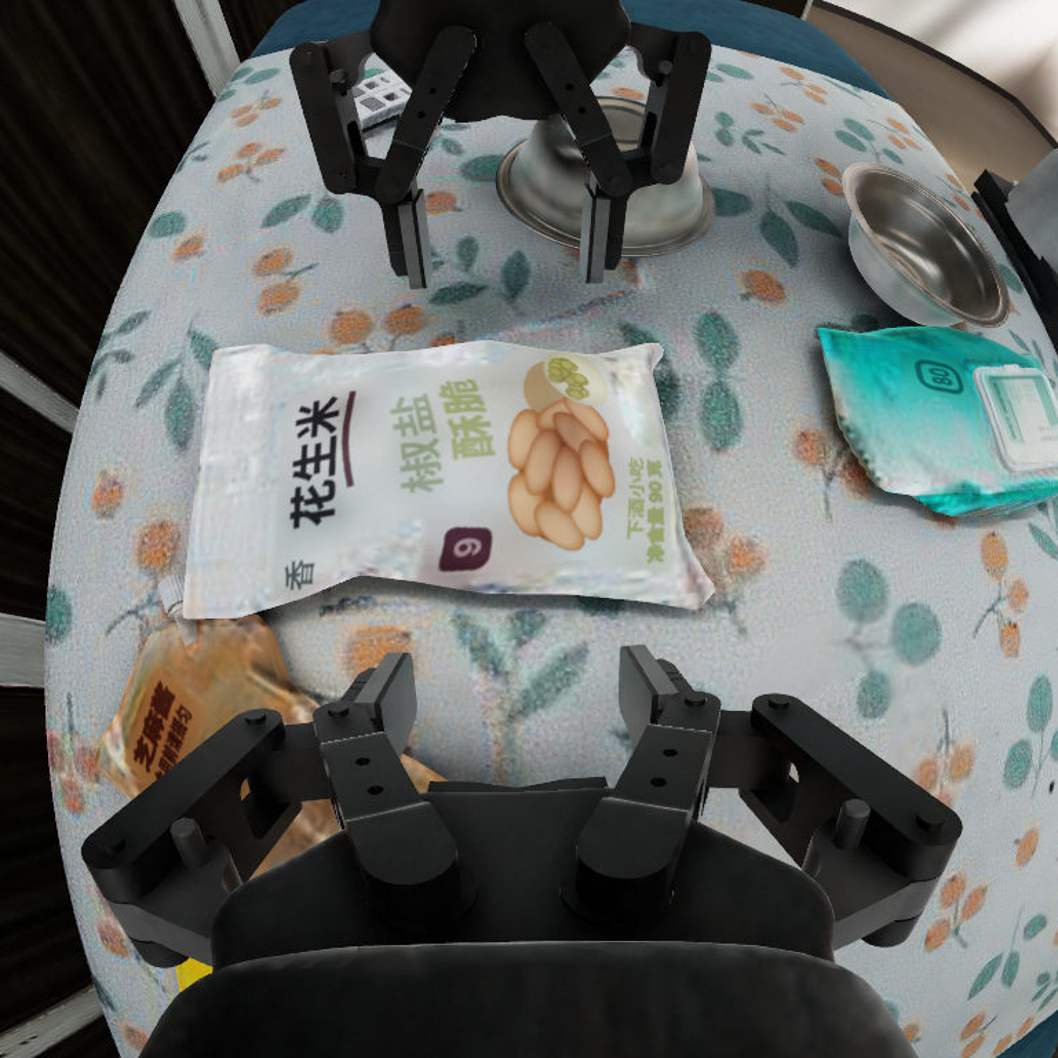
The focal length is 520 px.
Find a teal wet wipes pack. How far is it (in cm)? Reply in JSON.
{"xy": [991, 411], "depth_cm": 18.7}
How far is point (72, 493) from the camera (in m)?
0.206
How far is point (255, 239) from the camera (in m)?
0.247
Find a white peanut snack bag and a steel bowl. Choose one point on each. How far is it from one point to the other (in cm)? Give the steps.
White peanut snack bag: pixel (511, 451), depth ≈ 16.6 cm
Steel bowl: pixel (919, 225), depth ≈ 24.2 cm
Offset in the image plane ≈ 33.0 cm
Depth offset = 24.2 − 16.6 = 7.6 cm
Total distance = √(offset in the image plane² + depth offset²) = √(33.0² + 7.6²) = 33.9 cm
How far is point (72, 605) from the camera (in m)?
0.191
